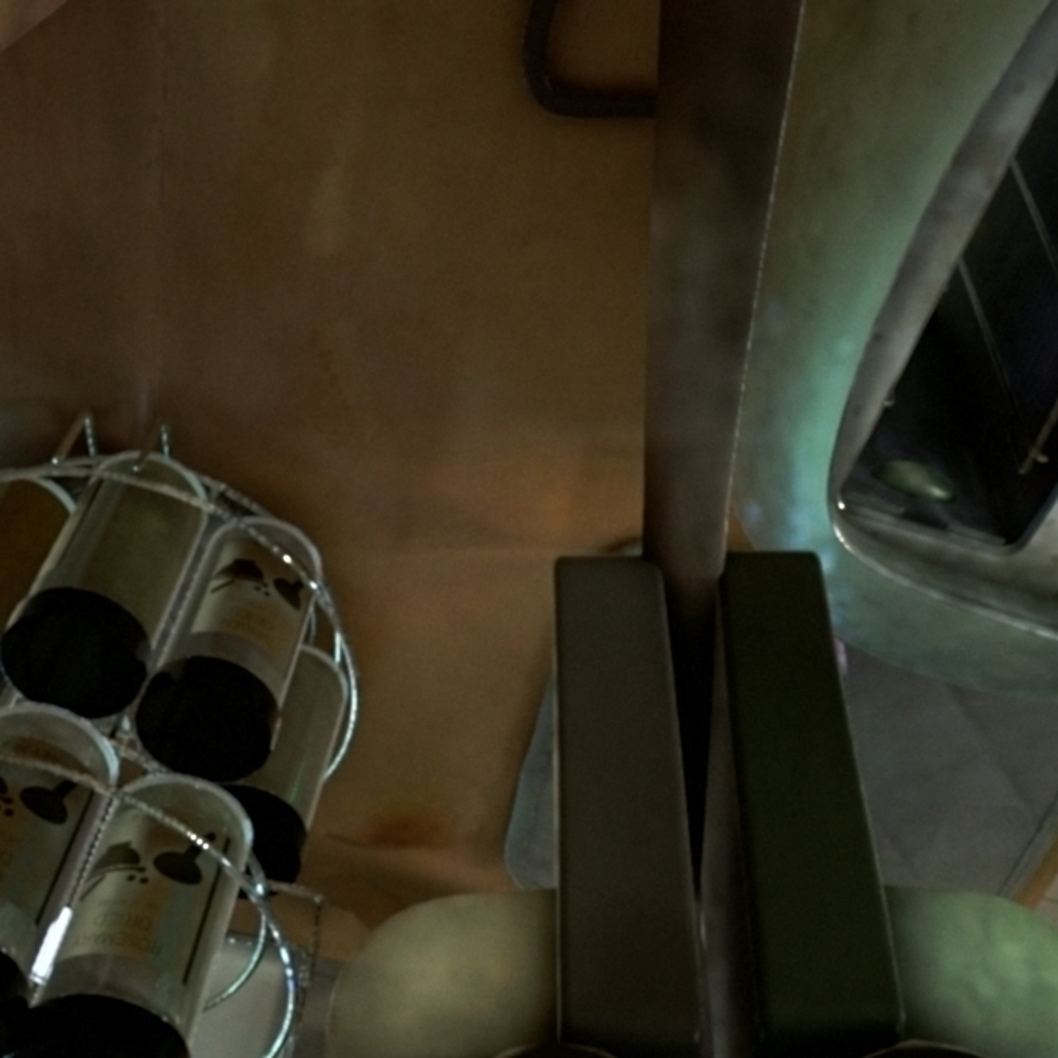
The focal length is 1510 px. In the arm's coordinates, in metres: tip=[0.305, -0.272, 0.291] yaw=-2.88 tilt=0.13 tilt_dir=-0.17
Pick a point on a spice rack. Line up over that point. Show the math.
Spice rack: at (295, 1022)
Going straight down, the gripper lands: above the picture
Error right in the picture ~ -0.106 m
Error up in the picture ~ -0.328 m
Picture right, in the arm's axes = (cos(yaw), sin(yaw)) = (cos(-2.88), sin(-2.88)) = (-0.966, -0.259)
Picture up, in the arm's axes = (-sin(yaw), cos(yaw)) = (0.259, -0.966)
Move = error right * picture right + error up * picture up = -0.106 * (-0.966, -0.259) + (-0.328) * (0.259, -0.966) = (0.017, 0.344) m
New position = tip + move = (0.305, -0.272) + (0.017, 0.344) = (0.322, 0.072) m
Length of the move = sqrt(0.017**2 + 0.344**2) = 0.344 m
Lined up to begin with (within 0.02 m)? 0.344 >= 0.02, so no
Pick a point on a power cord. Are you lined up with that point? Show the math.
Power cord: at (539, 46)
Going straight down, the gripper lands: above the picture
Error right in the picture ~ -0.050 m
Error up in the picture ~ -0.082 m
Picture right, in the arm's axes = (cos(yaw), sin(yaw)) = (cos(-2.88), sin(-2.88)) = (-0.966, -0.259)
Picture up, in the arm's axes = (-sin(yaw), cos(yaw)) = (0.259, -0.966)
Move = error right * picture right + error up * picture up = -0.050 * (-0.966, -0.259) + (-0.082) * (0.259, -0.966) = (0.027, 0.092) m
New position = tip + move = (0.305, -0.272) + (0.027, 0.092) = (0.332, -0.180) m
Length of the move = sqrt(0.027**2 + 0.092**2) = 0.096 m
Lined up (within 0.02 m)? 0.096 >= 0.02, so no
